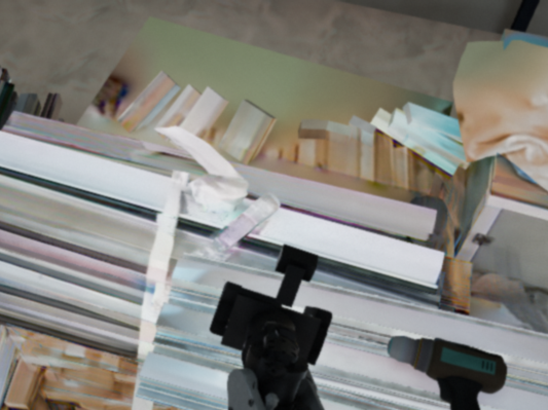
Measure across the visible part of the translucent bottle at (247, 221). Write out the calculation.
Real size ≈ 14.0 cm
Edge pixels: (219, 245), (276, 197)
Size in pixels = √((276 - 219)² + (245 - 197)²) = 75 px
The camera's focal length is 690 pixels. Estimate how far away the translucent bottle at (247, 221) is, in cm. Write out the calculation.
Distance = focal length × real size / size in pixels = 690 × 14.0 / 75 = 128.8 cm
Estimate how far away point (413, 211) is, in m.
1.441
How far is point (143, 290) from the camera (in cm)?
132.8
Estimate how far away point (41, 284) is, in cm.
132.8
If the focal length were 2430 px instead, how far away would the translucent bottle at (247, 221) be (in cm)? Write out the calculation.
Distance = focal length × real size / size in pixels = 2430 × 14.0 / 75 = 453.6 cm
